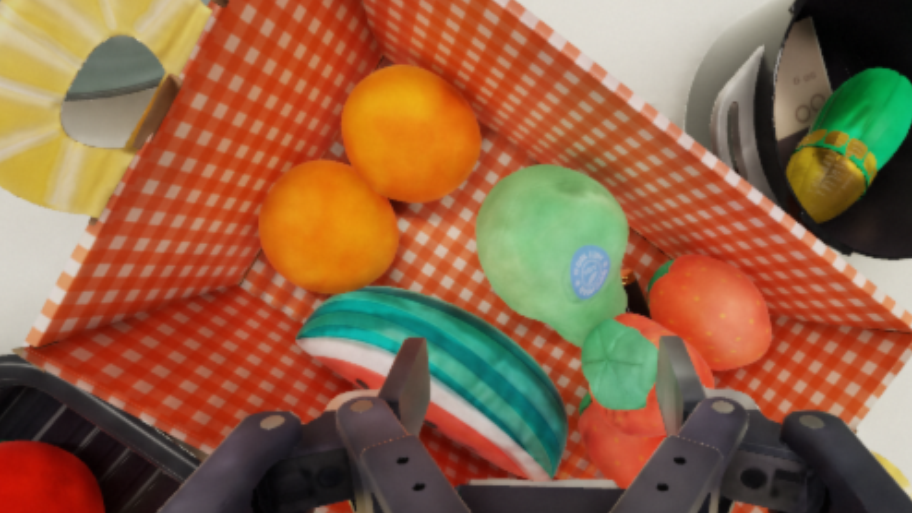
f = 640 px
How wide is the orange toy at x=414, y=122, for grasping purposes?
Answer: Somewhere near 5.6cm.
Edge to edge, how wide is the plush orange at x=300, y=211?
Answer: About 5.5cm across.
